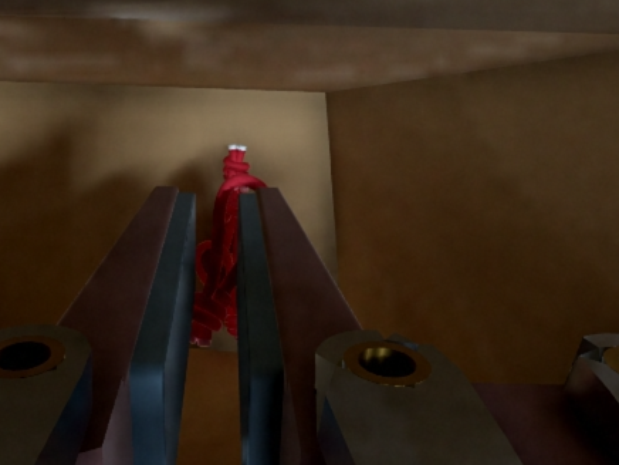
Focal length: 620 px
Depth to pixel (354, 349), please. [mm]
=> 46 millimeters.
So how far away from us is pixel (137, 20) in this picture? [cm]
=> 8.0 centimeters.
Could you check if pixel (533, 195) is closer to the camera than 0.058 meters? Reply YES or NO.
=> NO.
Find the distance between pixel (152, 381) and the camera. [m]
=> 0.052 meters.
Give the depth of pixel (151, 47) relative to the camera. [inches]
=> 4.0 inches.
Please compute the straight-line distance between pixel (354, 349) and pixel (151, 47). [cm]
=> 7.4 centimeters.
